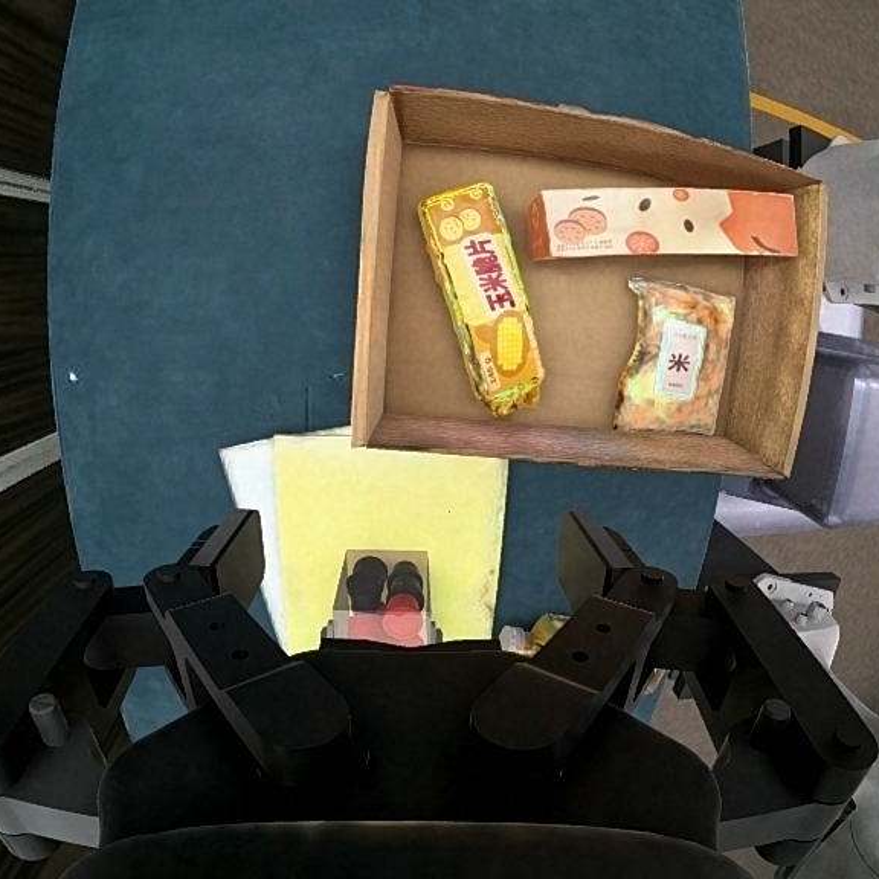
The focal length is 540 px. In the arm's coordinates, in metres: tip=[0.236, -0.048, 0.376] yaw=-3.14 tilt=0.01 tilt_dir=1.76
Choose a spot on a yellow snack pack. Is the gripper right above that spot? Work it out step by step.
Yellow snack pack: at (476, 247)
Going straight down, the gripper lands at: (411, 372)
Gap right in the picture ≈ 0.049 m
Gap up in the picture ≈ 0.105 m
Picture right, in the arm's axes = (cos(yaw), sin(yaw)) = (cos(-3.14), sin(-3.14)) = (-1.000, -0.002)
Picture up, in the arm's axes = (-sin(yaw), cos(yaw)) = (0.002, -1.000)
Move = gap right × picture right + gap up × picture up = 0.049 × (-1.000, -0.002) + 0.105 × (0.002, -1.000) = (-0.049, -0.105) m
Target = tip + move = (0.236, -0.048) + (-0.049, -0.105) = (0.187, -0.153) m
Distance to move = √((-0.049)² + (-0.105)²) = 0.116 m
Lined up (within 0.02 m)? 0.116 ≥ 0.02, so no
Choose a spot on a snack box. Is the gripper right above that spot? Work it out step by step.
Snack box: at (759, 226)
Going straight down, the gripper lands at: (411, 372)
Gap right in the picture ≈ 0.279 m
Gap up in the picture ≈ 0.143 m
Picture right, in the arm's axes = (cos(yaw), sin(yaw)) = (cos(-3.14), sin(-3.14)) = (-1.000, -0.002)
Picture up, in the arm's axes = (-sin(yaw), cos(yaw)) = (0.002, -1.000)
Move = gap right × picture right + gap up × picture up = 0.279 × (-1.000, -0.002) + 0.143 × (0.002, -1.000) = (-0.279, -0.144) m
Target = tip + move = (0.236, -0.048) + (-0.279, -0.144) = (-0.043, -0.192) m
Distance to move = √((-0.279)² + (-0.144)²) = 0.314 m
Lined up (within 0.02 m)? 0.314 ≥ 0.02, so no
